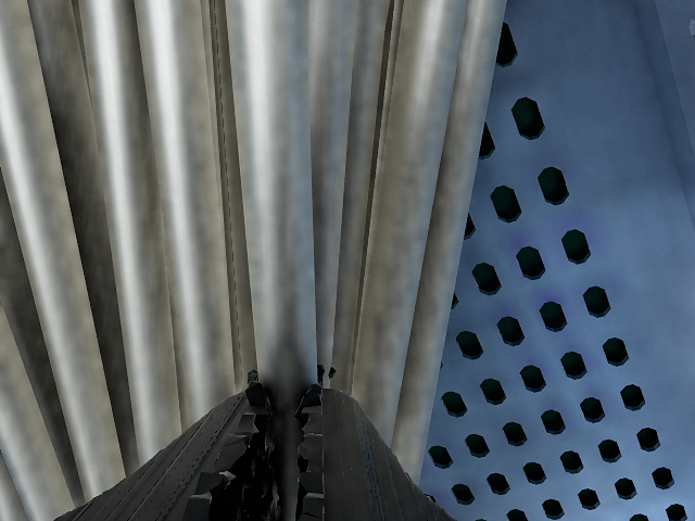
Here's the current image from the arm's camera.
Q: Estimate the true distance between the silver rod at 186,76 and the surface at 257,226.
A: roughly 1.8 cm
Q: What is the depth value of the silver rod at 186,76?
A: roughly 7.7 cm
Q: From the camera, how far is the surface at 257,226?
A: roughly 6.9 cm
Q: Work out how far the surface at 362,353 is from the camera's viewpoint.
A: roughly 9.7 cm
Q: Which is nearer to the camera, would you say: the surface at 406,119 or the surface at 681,370?
A: the surface at 406,119
Q: Tell which is farther away: the surface at 656,35 or the surface at 319,4.
A: the surface at 656,35
Q: how far between the surface at 406,119 and the surface at 72,255
A: roughly 4.1 cm
Q: What's the camera depth reading for the surface at 72,255?
A: roughly 9.2 cm
